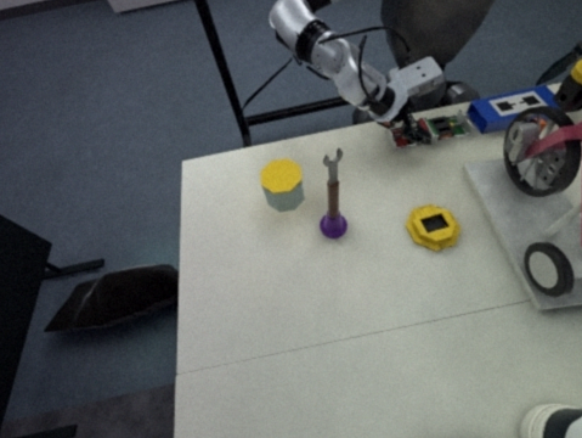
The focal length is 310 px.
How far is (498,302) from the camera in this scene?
0.429 m

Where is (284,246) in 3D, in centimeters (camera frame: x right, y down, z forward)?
(-1.0, 4.3, 51.1)

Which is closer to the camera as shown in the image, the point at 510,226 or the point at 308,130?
the point at 510,226

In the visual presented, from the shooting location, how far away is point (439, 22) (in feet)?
1.818

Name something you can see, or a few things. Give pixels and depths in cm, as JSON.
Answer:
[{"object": "trike", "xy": [546, 259], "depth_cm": 38.7}, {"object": "octagonal transparent container", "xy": [286, 179], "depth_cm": 50.1}, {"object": "spanner", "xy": [334, 194], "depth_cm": 41.6}]

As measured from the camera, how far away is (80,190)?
1748 mm

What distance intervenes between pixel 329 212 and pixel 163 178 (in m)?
1.492

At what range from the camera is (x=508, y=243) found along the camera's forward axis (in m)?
0.454

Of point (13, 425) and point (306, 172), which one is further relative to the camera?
point (13, 425)

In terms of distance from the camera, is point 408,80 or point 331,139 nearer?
point 408,80

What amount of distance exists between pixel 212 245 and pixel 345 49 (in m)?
0.379

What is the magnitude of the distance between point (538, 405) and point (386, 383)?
0.557ft

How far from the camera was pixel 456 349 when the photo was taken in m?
0.408

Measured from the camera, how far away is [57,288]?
145.6 centimetres

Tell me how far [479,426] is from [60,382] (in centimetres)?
148.4

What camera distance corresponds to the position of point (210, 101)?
2007 millimetres

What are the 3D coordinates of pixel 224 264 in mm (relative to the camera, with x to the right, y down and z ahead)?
(-110, 73, 509)

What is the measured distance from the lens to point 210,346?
17.68 inches
